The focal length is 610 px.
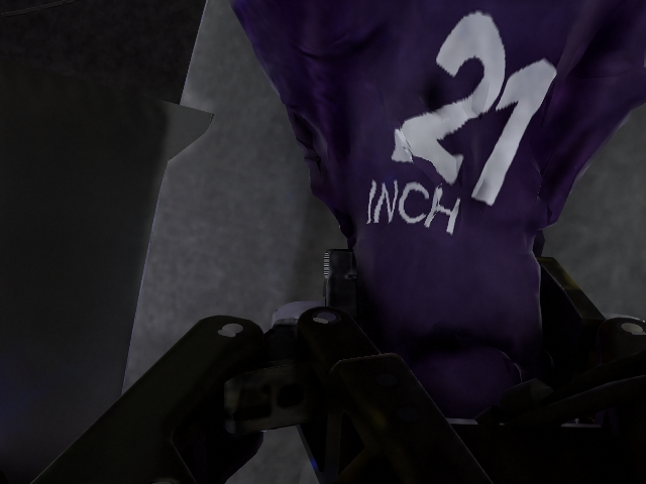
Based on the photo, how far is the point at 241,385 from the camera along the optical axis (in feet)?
0.382

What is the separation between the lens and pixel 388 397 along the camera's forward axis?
92 millimetres

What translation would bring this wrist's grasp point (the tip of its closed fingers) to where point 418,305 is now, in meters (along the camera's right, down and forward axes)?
(-0.012, 0.001, -0.043)

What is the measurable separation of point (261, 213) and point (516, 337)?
11.5 centimetres

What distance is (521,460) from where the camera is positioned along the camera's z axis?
0.090 m

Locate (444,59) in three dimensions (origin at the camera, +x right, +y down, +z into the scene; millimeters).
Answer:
(24, -36, 122)

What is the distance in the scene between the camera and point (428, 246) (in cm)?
12.8

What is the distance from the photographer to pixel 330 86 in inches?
5.29

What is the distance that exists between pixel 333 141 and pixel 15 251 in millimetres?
151

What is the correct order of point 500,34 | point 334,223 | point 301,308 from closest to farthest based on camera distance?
point 500,34
point 301,308
point 334,223

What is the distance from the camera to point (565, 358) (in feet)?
0.459

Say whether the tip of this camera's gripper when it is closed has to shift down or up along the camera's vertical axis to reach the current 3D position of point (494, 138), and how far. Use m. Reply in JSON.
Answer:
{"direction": "up", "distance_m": 0.034}

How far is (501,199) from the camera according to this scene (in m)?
0.134

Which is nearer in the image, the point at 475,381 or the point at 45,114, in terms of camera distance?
the point at 475,381

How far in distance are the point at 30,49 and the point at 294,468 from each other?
0.907 m

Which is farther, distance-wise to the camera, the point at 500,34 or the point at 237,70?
the point at 237,70

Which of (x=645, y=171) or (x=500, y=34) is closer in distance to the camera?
(x=500, y=34)

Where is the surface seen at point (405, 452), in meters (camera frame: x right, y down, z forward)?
(0.011, 0.028, 0.081)

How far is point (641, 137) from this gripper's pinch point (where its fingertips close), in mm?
112

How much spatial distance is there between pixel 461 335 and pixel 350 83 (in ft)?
0.194

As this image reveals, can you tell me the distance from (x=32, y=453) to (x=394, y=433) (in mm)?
211

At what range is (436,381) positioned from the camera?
127 mm

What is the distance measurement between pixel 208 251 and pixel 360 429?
14.8cm

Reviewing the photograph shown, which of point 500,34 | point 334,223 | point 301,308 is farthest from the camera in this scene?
point 334,223

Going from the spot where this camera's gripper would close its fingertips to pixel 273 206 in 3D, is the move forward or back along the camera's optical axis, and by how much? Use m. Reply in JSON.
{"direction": "forward", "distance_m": 0.050}

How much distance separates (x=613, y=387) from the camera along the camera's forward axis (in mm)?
85

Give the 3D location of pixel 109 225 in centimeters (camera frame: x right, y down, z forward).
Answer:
(-8.1, -0.6, 23.3)
